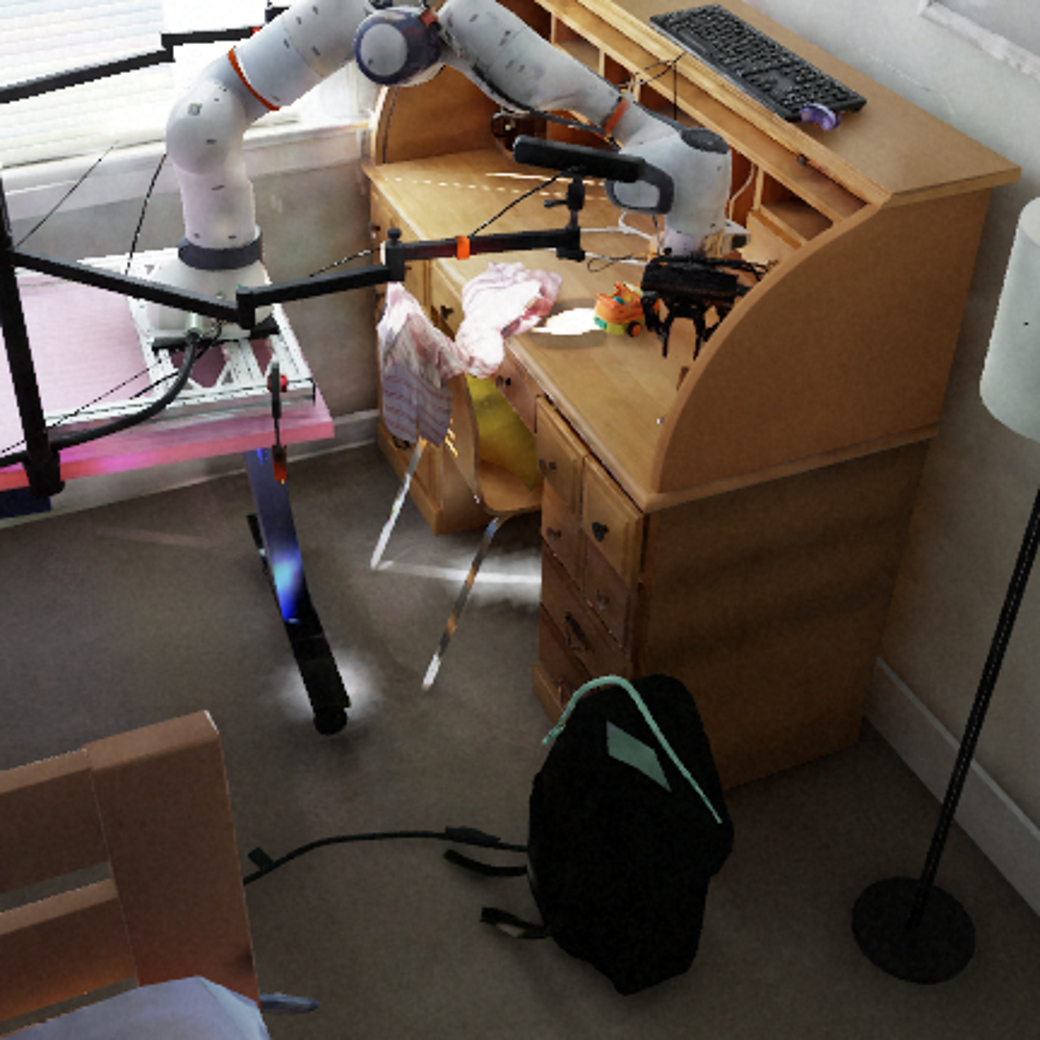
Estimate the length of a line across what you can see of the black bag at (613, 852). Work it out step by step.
Real span ≈ 40.2 cm
Edges: (544, 938), (707, 736)
Apparent span = sqrt((707 - 544)^2 + (938 - 736)^2) = 260 px
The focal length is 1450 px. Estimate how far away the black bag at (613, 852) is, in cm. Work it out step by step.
Depth = focal length * real span / apparent span = 1450 * 40.2 / 260 = 224.2 cm
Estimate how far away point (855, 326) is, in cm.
206.3
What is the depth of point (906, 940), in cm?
233.9
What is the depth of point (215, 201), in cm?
221.5
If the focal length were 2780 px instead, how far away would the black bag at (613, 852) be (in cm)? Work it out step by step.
Depth = focal length * real span / apparent span = 2780 * 40.2 / 260 = 429.8 cm
